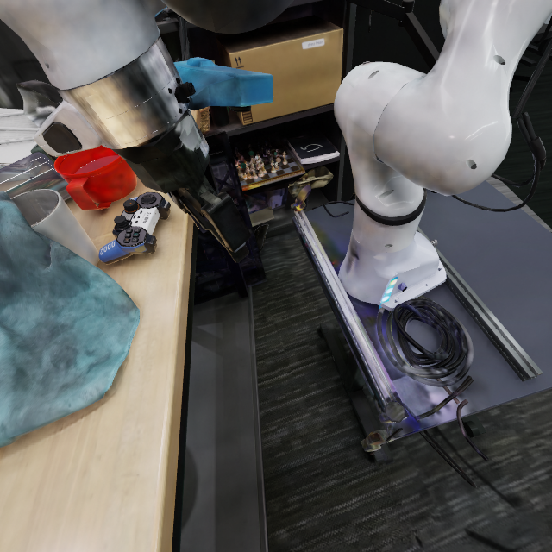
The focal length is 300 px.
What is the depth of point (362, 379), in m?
1.149
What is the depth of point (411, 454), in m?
1.111
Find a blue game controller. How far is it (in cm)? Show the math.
Position in the image: (133, 234)
Opposite edges: (114, 220), (156, 240)
Apparent size = √((156 − 114)² + (240 − 220)²) = 47 px
True size ≈ 7.2 cm
Depth = focal length × true size ÷ apparent size = 300 × 7.2 ÷ 47 = 46.0 cm
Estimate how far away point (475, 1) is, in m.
0.297
